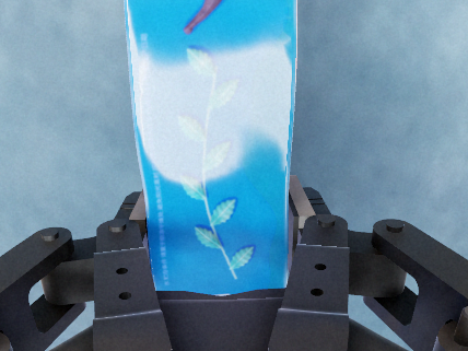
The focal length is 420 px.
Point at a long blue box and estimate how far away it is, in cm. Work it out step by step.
Location: (210, 147)
Edges: (127, 55), (297, 55)
Size in pixels = 297 − 127 = 170 px
True size ≈ 4.5 cm
Distance from the camera = focal length × true size ÷ size in pixels = 420 × 4.5 ÷ 170 = 11.1 cm
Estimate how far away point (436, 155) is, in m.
0.22
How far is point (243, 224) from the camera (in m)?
0.12
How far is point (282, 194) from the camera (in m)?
0.12
